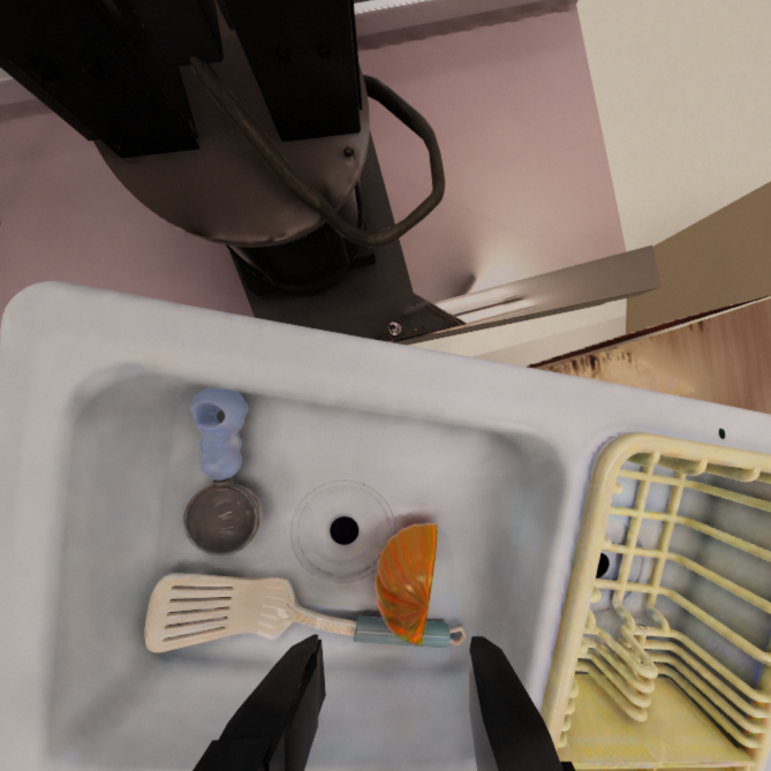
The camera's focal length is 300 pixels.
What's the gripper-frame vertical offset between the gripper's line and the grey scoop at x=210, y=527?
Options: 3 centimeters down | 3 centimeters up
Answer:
3 centimeters up
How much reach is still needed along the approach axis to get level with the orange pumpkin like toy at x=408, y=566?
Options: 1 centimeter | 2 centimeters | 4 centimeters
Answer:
4 centimeters
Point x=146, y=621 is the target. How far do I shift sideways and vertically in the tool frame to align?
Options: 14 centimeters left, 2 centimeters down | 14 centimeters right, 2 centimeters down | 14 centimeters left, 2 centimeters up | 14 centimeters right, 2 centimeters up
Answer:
14 centimeters left, 2 centimeters down
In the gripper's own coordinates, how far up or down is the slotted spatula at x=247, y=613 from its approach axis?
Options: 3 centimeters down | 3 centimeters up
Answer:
3 centimeters down
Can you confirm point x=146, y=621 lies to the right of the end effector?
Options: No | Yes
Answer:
No
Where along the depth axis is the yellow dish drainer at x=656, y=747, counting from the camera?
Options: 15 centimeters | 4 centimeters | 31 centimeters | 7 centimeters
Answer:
15 centimeters
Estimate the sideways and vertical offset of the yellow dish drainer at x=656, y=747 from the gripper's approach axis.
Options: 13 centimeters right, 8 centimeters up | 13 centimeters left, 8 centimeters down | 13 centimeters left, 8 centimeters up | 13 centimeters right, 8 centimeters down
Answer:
13 centimeters right, 8 centimeters down
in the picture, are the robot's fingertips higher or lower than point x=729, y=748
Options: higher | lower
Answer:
higher
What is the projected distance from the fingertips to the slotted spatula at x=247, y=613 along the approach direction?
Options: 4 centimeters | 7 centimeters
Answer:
7 centimeters
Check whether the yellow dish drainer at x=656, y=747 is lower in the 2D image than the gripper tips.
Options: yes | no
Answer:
yes
